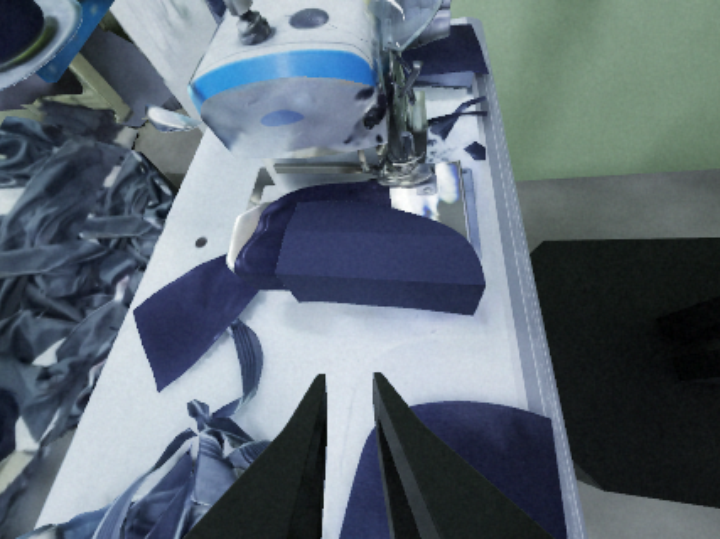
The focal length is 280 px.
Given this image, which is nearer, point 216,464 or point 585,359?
point 216,464

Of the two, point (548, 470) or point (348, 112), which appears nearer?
point (348, 112)

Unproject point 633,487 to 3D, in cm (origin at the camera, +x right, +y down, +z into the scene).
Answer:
(54.9, 44.4, 62.5)

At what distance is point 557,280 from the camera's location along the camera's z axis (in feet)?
2.713

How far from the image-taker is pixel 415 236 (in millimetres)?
229

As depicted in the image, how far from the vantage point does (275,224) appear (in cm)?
25.8

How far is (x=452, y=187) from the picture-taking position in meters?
0.255

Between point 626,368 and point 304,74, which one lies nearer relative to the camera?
point 304,74

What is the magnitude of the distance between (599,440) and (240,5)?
93.2cm

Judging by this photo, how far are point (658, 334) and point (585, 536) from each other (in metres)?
0.732

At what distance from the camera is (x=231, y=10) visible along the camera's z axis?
142 mm

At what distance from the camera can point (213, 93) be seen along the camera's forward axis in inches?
6.32

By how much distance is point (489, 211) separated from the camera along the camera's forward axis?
1.210ft

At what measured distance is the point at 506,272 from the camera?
0.332 metres

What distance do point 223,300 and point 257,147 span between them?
0.221 m

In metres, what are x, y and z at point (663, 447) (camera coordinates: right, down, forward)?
(0.629, 0.372, 0.648)

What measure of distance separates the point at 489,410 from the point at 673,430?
0.701 meters
